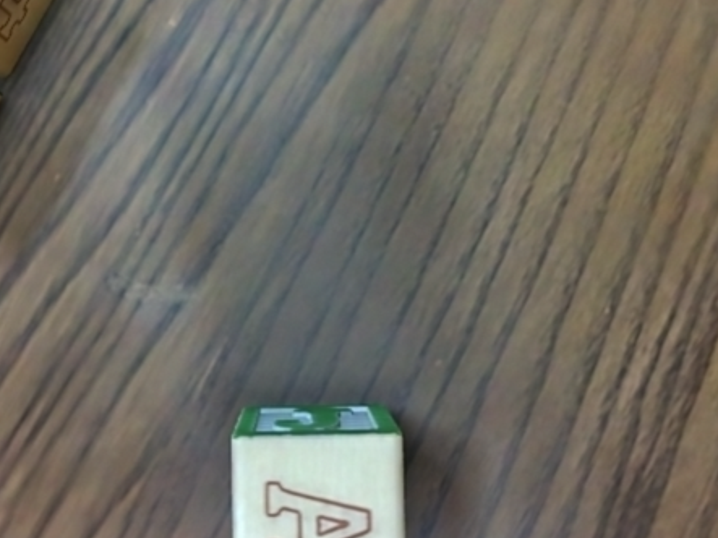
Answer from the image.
As the crow flies, the spot at (132, 537) to the wooden alphabet block seen at (320, 467) is 5 centimeters.
Between the wooden alphabet block seen at (320, 467) and the spot at (406, 258), the one closer to the camera is the wooden alphabet block seen at (320, 467).
For the spot at (352, 473) versus the spot at (132, 537), the deeper object is the spot at (132, 537).
The depth of the spot at (671, 391) is 17 centimeters.
